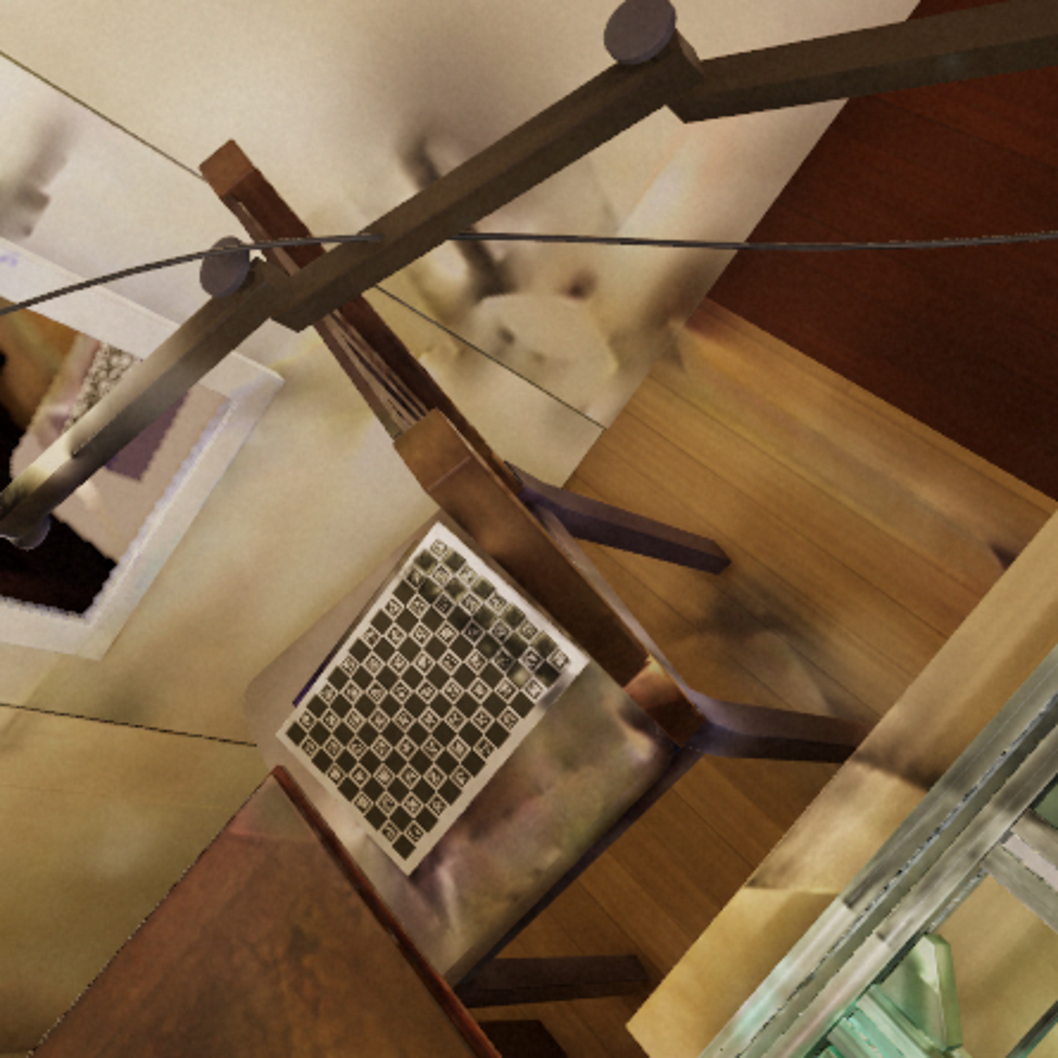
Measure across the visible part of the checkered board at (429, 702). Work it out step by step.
Actual size ≈ 18.6 cm
Edges: (349, 635), (501, 763)
Size in pixels = √((501 - 349)² + (763 - 635)²) = 199 px
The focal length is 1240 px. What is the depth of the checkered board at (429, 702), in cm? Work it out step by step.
Depth = focal length · actual size / size in pixels = 1240 · 18.6 / 199 = 115.9 cm
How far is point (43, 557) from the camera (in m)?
1.254
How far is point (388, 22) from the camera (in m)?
1.171
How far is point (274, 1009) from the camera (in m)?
0.833
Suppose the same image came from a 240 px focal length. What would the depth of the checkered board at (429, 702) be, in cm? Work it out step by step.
Depth = focal length · actual size / size in pixels = 240 · 18.6 / 199 = 22.4 cm
